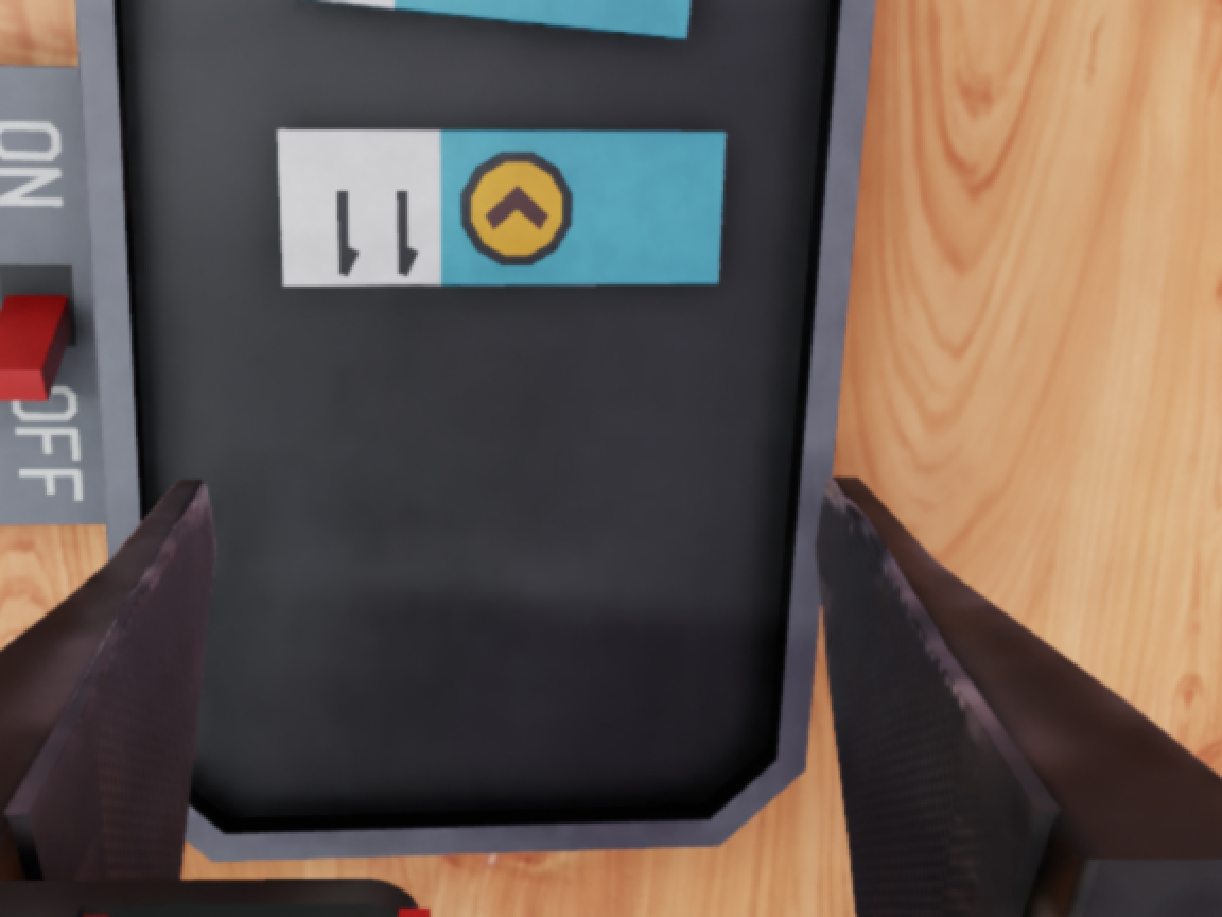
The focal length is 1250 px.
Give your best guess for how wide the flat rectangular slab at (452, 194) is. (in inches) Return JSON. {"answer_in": 1.0}
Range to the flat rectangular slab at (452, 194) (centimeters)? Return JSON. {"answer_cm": 21.2}
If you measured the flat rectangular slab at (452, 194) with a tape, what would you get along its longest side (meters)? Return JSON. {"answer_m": 0.076}
